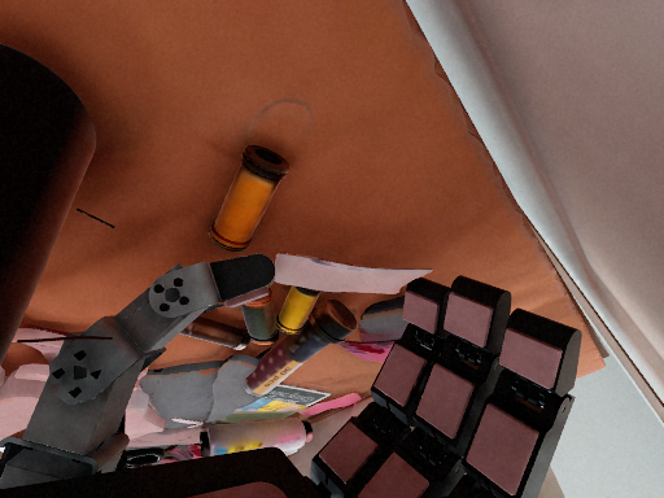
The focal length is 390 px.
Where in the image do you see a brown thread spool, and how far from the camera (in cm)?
(209, 332), 26.0 cm

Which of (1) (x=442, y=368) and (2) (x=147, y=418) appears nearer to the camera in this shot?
(1) (x=442, y=368)

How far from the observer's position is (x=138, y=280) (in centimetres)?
23.1

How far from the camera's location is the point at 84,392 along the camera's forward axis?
0.502 feet

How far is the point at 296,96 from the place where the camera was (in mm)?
163

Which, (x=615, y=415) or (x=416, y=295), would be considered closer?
(x=416, y=295)

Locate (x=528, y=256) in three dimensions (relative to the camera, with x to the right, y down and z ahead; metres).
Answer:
(0.148, 0.005, 0.293)

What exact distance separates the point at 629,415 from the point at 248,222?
185.5cm

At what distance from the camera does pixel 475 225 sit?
25.2 cm

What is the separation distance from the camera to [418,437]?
0.696 feet

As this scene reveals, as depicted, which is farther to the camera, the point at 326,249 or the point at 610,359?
the point at 610,359

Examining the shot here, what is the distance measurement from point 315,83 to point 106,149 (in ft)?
0.304

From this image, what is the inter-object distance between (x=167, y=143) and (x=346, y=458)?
184mm

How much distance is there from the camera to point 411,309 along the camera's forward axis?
0.759 ft

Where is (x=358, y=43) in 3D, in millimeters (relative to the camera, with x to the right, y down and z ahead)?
(10, -80, 151)

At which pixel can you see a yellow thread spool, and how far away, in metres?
(295, 306), 0.255 metres

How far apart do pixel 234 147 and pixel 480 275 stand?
0.214 metres

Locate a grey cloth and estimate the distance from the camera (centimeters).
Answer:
[200, 396], 33.9 centimeters

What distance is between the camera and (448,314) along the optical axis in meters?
0.202

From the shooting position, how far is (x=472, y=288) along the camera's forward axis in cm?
19.4

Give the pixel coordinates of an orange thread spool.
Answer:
(240, 199)
